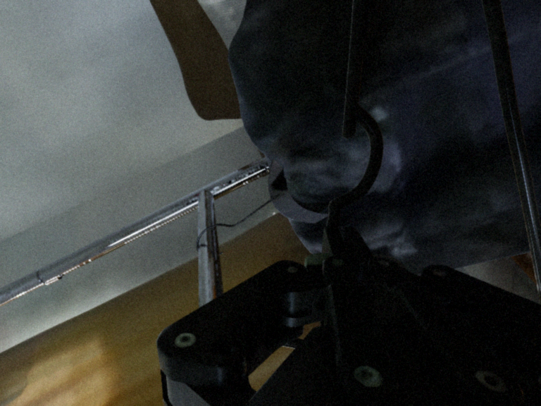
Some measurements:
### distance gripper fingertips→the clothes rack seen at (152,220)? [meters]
0.351 m

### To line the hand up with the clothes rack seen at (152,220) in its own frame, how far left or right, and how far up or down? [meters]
left 0.209 m, then down 0.089 m

